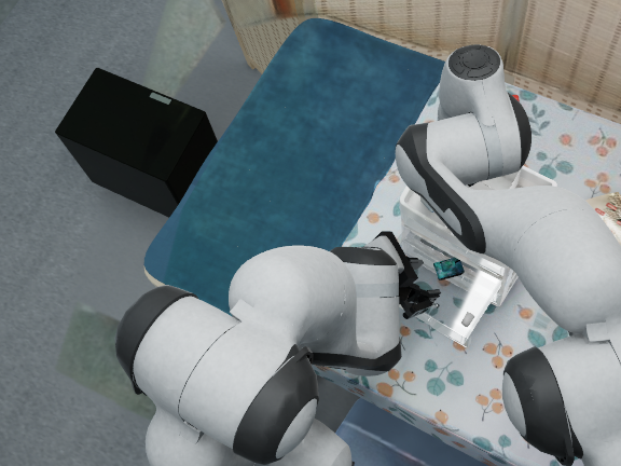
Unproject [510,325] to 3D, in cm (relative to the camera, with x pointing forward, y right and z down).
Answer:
(145.2, 36.9, 17.0)

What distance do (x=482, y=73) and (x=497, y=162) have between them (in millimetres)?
119

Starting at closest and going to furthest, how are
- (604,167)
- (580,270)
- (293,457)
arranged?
(580,270) < (293,457) < (604,167)

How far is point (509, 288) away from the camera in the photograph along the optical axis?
146.5 cm

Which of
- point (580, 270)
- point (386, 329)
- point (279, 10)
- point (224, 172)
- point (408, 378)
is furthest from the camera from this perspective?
point (279, 10)

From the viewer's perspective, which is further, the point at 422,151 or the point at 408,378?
the point at 408,378

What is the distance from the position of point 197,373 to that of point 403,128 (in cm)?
104.2

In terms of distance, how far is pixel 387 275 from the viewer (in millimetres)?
1095

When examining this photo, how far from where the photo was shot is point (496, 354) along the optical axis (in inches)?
56.38

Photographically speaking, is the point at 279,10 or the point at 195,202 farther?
the point at 279,10

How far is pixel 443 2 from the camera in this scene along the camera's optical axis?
1.85m

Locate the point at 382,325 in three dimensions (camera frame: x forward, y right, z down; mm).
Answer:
(1087, 99, 127)

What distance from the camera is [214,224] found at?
1619mm

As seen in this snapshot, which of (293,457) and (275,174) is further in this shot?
(275,174)

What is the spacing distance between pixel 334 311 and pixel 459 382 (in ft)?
2.12

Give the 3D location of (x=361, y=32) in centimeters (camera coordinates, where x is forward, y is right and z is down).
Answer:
(178.9, 11.6, -45.5)

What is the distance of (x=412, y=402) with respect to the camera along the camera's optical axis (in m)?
1.41

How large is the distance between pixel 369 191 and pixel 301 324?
2.770 feet

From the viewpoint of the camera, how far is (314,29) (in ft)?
5.94

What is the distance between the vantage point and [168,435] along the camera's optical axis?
79.7 centimetres

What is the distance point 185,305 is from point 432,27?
1354mm

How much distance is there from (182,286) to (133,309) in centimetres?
79.8

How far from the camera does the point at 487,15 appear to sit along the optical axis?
1879mm
